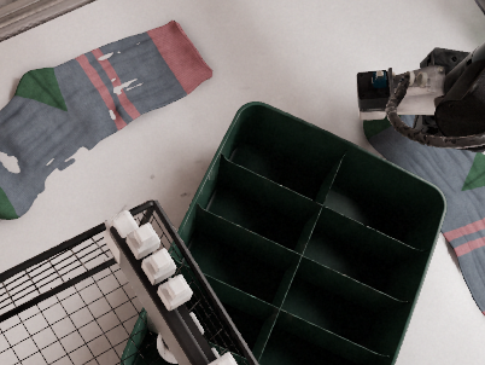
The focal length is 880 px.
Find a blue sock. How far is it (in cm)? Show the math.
Location: (54, 106)
Edges: (34, 68), (92, 148)
Span in pixels = √((92 − 34)² + (148 − 68)²) = 99 px
Real span ≈ 10.4 cm
Depth = focal length × real span ÷ span in pixels = 880 × 10.4 ÷ 99 = 92.4 cm
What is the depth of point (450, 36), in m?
1.047
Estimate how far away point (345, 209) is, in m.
0.954
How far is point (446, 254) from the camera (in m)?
0.966
